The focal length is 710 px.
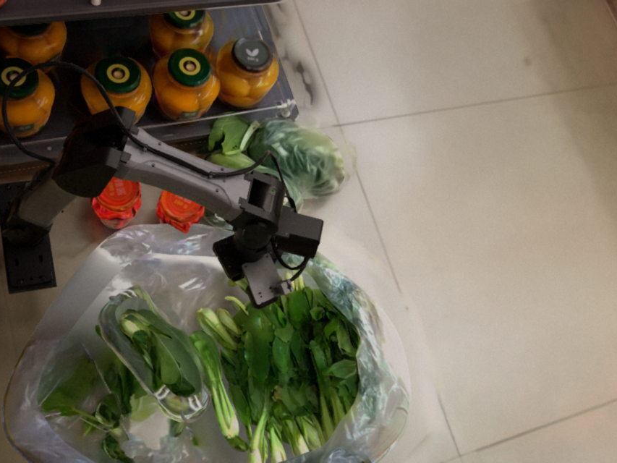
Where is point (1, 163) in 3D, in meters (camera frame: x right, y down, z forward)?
(-0.584, -0.130, 1.343)

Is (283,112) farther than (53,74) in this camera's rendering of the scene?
Yes

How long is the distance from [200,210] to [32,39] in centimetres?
45.1

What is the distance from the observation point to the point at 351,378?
1.32m

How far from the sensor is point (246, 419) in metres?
1.32

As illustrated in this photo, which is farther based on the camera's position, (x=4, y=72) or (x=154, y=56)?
(x=154, y=56)

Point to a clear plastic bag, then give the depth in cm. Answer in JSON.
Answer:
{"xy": [126, 351], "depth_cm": 120.3}

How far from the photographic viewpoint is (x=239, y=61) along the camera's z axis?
141.2 centimetres

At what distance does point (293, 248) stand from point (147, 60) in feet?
2.21

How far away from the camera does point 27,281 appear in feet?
4.06

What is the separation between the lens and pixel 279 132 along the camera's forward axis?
1518 mm

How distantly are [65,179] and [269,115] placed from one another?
0.68 metres

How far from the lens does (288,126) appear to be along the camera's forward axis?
152.9 centimetres

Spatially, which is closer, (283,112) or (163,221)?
(163,221)

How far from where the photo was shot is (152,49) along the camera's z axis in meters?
1.53

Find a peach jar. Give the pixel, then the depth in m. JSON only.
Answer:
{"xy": [182, 83], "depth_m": 1.360}

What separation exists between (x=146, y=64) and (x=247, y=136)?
26.5 cm

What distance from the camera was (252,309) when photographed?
1.38 m

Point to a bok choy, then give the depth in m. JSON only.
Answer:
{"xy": [276, 312], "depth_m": 1.179}

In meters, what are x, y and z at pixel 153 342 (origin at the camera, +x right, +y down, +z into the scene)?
(-0.276, 0.198, 1.258)
